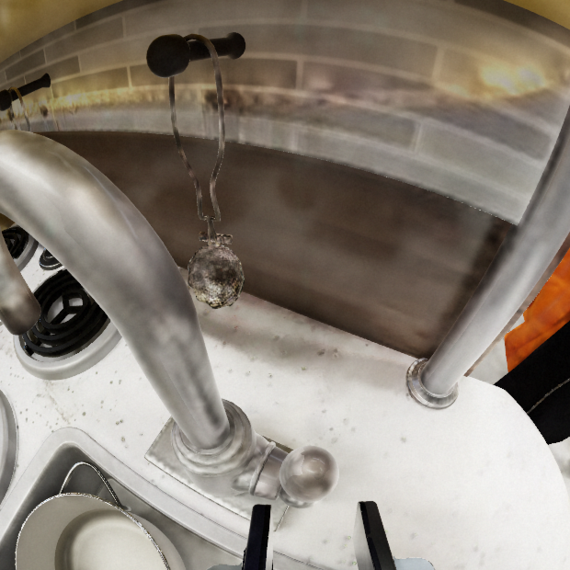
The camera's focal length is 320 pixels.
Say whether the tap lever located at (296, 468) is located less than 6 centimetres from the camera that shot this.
No
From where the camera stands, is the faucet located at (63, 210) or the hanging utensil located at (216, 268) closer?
The faucet
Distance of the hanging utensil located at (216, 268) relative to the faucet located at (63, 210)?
About 14.4 centimetres
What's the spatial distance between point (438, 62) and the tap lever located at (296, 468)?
About 14.9 centimetres
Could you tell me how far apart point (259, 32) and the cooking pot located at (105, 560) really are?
About 36.2 centimetres
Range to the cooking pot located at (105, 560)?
About 15.6 centimetres
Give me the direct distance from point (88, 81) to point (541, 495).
About 44.6 centimetres
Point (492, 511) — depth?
About 14.2 centimetres
